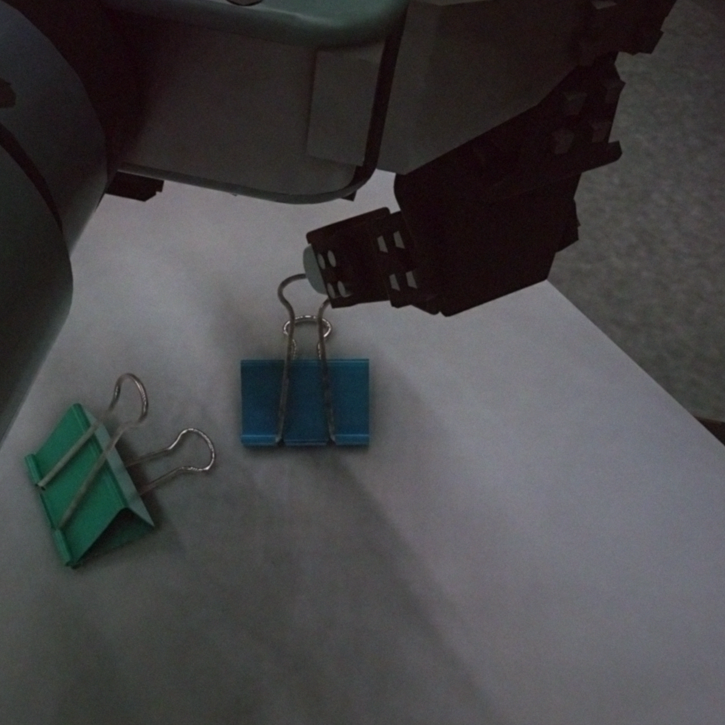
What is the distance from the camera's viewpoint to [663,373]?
1.106 m

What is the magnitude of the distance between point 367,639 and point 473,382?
0.319 feet

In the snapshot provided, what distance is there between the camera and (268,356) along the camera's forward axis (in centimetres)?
31.4

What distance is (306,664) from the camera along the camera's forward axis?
0.249 metres

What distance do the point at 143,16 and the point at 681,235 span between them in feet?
4.074

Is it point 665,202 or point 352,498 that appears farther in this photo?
point 665,202

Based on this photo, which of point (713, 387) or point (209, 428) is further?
point (713, 387)

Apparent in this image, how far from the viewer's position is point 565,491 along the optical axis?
0.282 metres

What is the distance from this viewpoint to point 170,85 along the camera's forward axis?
0.119m

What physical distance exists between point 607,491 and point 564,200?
147mm

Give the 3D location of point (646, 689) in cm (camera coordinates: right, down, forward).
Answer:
(7.8, 9.0, 24.5)

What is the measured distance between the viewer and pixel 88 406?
0.300 metres

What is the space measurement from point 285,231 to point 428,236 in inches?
7.93

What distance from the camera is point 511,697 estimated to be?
24.4cm

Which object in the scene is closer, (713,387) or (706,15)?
(713,387)

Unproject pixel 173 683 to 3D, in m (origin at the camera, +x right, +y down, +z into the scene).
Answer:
(-0.052, 0.088, 0.245)

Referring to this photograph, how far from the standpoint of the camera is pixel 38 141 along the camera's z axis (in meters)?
0.096
